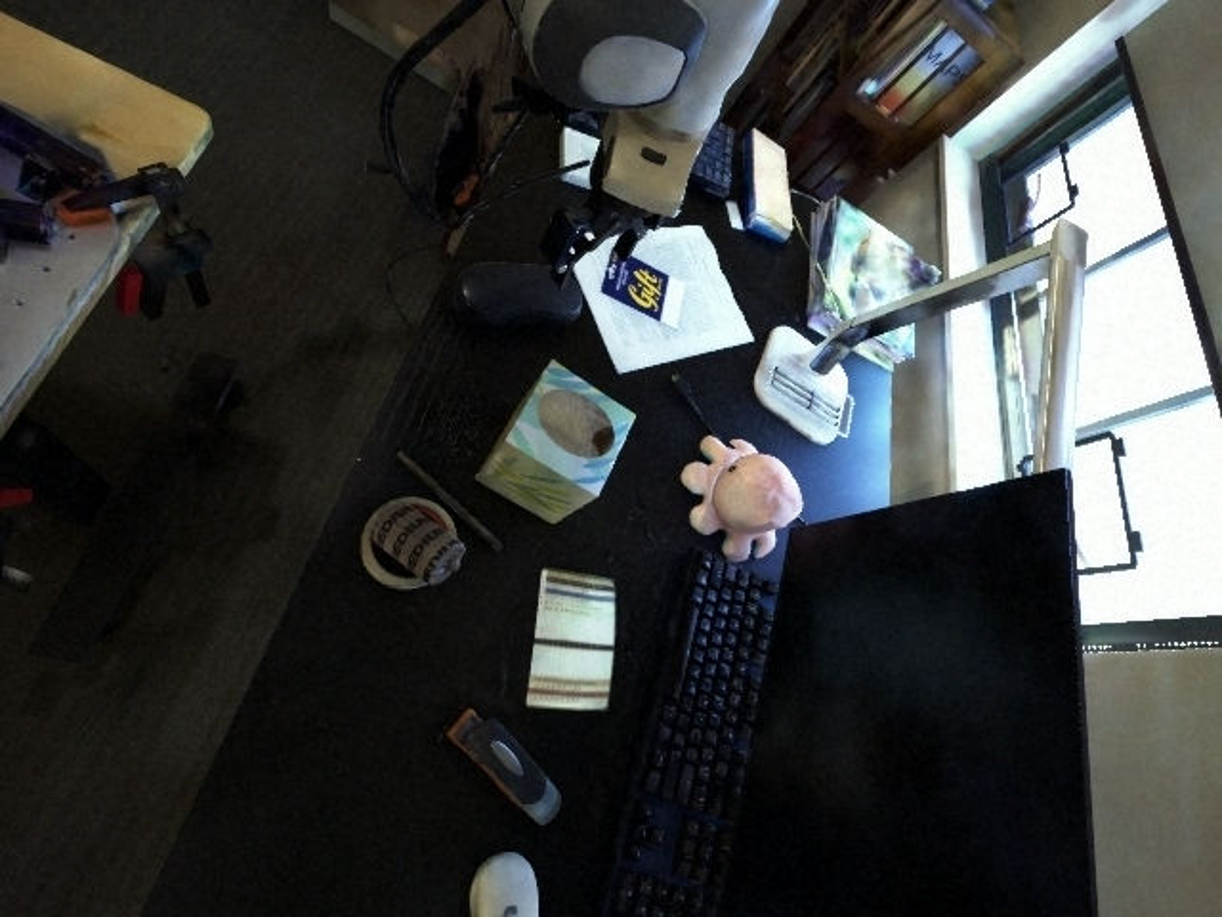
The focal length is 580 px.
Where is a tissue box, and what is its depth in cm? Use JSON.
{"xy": [524, 467], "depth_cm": 59.7}
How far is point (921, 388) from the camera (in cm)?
120.0
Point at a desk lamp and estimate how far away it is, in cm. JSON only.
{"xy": [1068, 283], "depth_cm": 62.5}
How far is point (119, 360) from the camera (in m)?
1.180
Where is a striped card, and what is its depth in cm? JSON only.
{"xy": [562, 682], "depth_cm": 64.2}
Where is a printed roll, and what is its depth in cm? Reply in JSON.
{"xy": [413, 551], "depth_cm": 56.0}
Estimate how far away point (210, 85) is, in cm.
145.4
